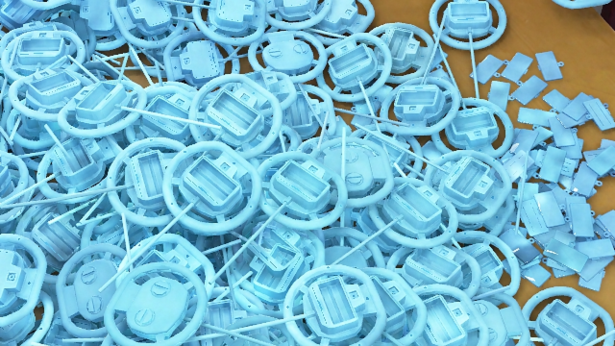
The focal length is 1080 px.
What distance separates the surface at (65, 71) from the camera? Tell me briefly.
Looks like 130 cm.
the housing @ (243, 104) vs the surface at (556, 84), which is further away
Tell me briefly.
I think the surface at (556, 84).
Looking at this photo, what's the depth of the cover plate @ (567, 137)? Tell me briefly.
Somewhere near 136 cm.
